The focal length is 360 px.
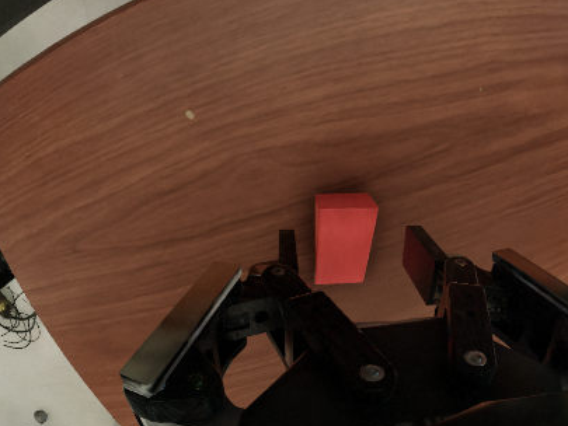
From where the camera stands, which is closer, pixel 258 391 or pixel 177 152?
pixel 177 152

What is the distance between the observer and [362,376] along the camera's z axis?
0.229 ft

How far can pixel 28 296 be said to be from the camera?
23.1 cm

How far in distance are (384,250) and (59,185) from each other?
0.212 m

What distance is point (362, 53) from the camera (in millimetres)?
176

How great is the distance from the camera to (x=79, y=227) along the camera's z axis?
0.691 ft

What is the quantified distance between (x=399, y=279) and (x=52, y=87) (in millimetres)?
251

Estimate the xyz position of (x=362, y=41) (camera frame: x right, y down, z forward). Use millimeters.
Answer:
(42, -92, 174)

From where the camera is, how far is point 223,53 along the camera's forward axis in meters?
0.176

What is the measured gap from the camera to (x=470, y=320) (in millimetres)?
84

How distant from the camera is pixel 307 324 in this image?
8.8 cm

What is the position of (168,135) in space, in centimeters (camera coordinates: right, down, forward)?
(-6.4, -4.4, 19.1)

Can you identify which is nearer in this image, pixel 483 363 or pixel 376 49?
pixel 483 363

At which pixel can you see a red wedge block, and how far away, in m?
[340,212], 0.180 m

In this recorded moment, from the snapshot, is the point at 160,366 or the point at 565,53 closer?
the point at 160,366

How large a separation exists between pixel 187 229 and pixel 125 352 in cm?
12.4

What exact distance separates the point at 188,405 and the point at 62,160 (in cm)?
18.9

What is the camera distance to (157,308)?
231 mm
